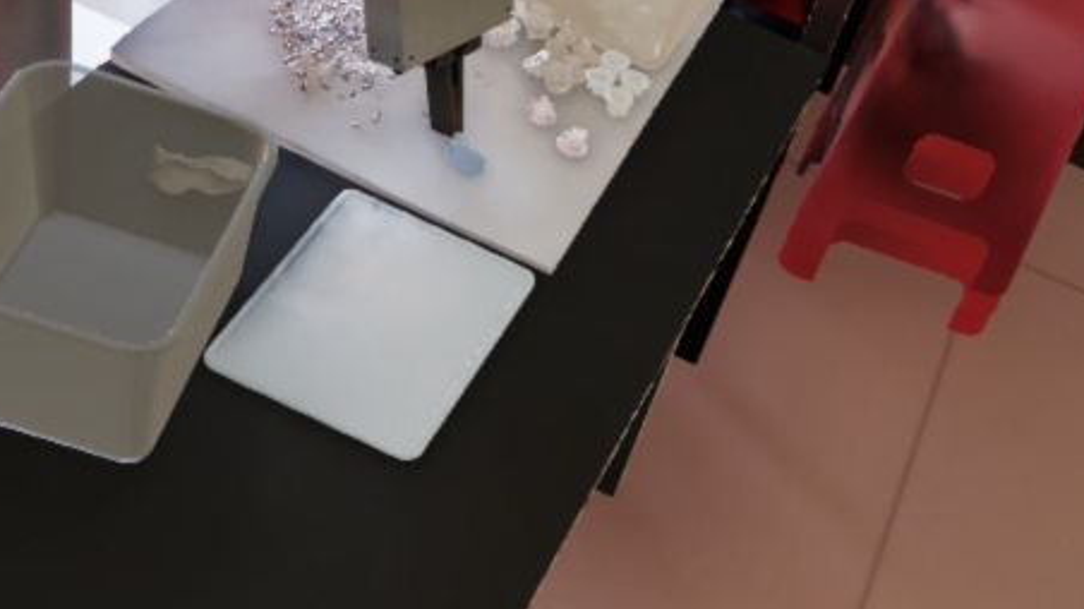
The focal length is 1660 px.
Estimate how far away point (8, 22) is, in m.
1.88
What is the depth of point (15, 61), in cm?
192.3
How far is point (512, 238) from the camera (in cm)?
148.1
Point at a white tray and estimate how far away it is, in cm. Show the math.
Location: (404, 288)
Edges: (273, 271), (474, 372)
Apparent size = √((474 - 273)² + (372 - 271)²) = 225 px
Real size ≈ 18.9 cm
Depth = focal length × real size / apparent size = 1660 × 18.9 / 225 = 139.4 cm
